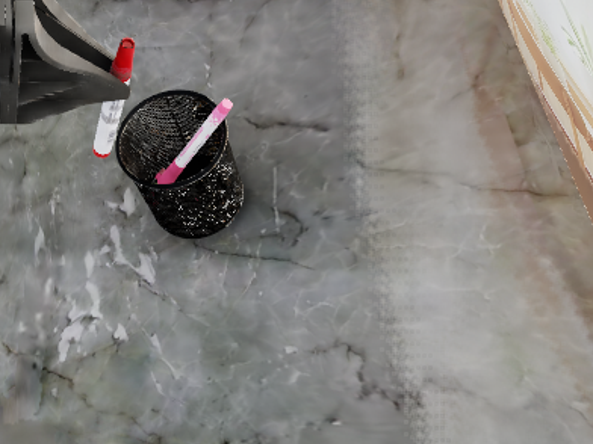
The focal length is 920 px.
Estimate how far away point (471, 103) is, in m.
0.797
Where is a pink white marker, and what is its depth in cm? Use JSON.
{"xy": [189, 150], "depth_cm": 73.6}
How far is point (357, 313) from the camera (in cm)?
72.9
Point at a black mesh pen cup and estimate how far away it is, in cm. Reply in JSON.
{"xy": [183, 222], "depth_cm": 75.5}
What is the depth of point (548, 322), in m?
0.700
